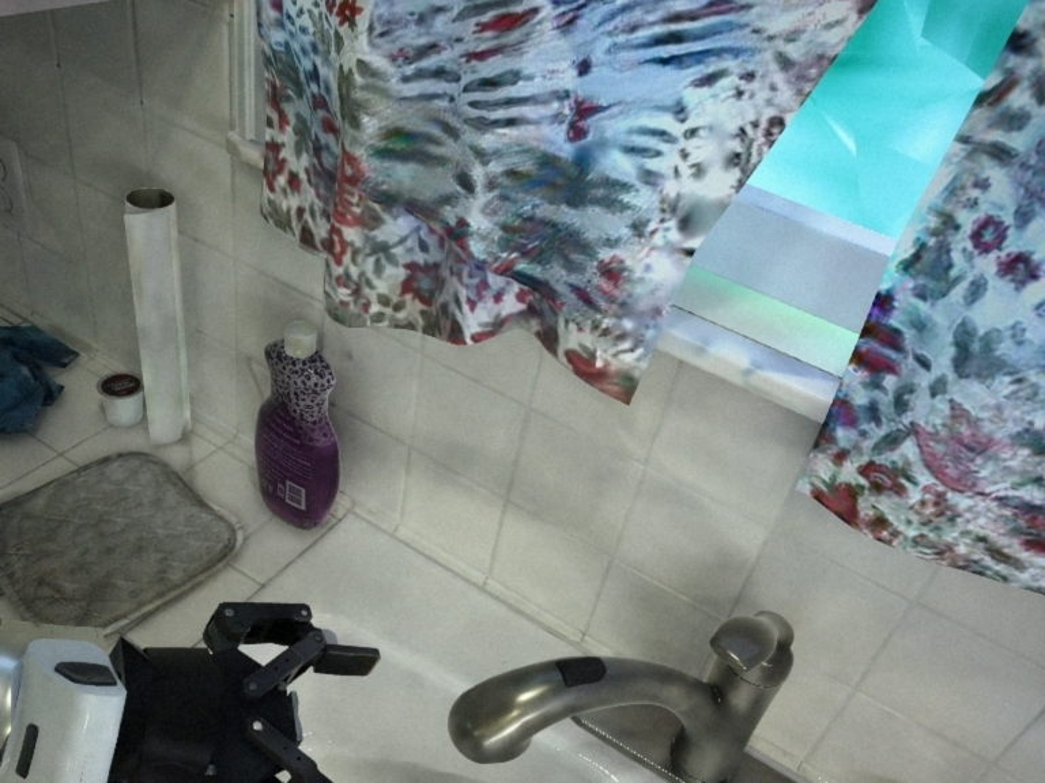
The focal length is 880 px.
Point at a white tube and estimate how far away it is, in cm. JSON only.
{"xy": [153, 244], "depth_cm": 80.6}
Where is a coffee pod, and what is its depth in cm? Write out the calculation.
Location: (114, 388)
Edge pixels: (120, 371), (120, 426)
Span in pixels = 426 − 371 = 55 px
True span ≈ 6.1 cm
Depth = focal length × true span / span in pixels = 880 × 6.1 / 55 = 97.6 cm
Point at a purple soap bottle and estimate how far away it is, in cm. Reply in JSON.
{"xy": [308, 441], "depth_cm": 81.4}
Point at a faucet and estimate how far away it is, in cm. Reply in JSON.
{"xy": [472, 726], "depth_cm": 55.1}
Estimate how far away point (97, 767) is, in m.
0.36
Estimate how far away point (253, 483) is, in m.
0.93
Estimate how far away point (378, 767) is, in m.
0.90
